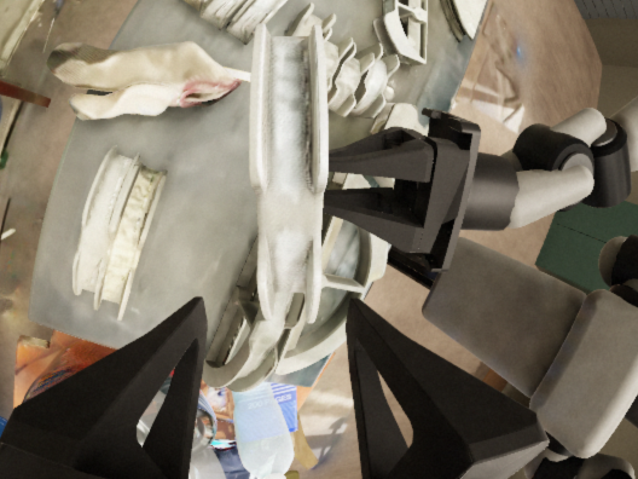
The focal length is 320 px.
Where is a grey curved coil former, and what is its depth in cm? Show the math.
Pixel: (293, 99)
Endpoints: (249, 172), (327, 172)
Apparent size = 327 - 249 = 78 px
Physical size: about 3.2 cm
Depth = focal length * physical size / apparent size = 320 * 3.2 / 78 = 13.1 cm
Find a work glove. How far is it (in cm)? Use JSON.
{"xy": [129, 76], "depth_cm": 25.6}
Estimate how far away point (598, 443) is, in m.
0.204
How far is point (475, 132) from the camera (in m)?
0.147
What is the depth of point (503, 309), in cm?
40.9
